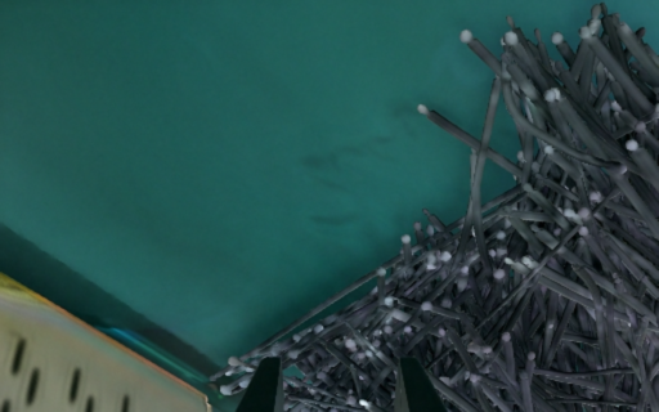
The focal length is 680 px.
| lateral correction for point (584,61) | right |
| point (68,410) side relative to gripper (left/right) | left |
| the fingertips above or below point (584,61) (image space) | below |
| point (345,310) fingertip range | 6.5 cm |
